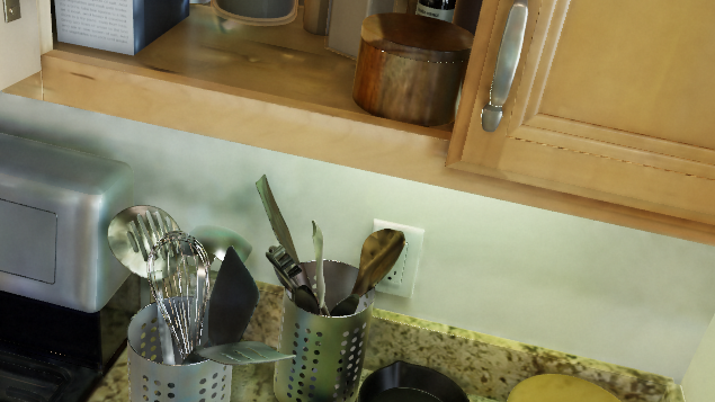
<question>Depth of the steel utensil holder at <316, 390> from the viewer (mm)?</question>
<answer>Around 940 mm.</answer>
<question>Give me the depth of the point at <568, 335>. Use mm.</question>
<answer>I'd estimate 993 mm.</answer>
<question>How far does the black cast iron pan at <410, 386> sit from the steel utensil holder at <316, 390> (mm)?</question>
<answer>Approximately 165 mm.</answer>
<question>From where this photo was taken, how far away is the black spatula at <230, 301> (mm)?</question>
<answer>Estimated at 775 mm.</answer>
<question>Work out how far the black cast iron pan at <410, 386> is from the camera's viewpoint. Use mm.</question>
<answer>Maybe 1040 mm.</answer>
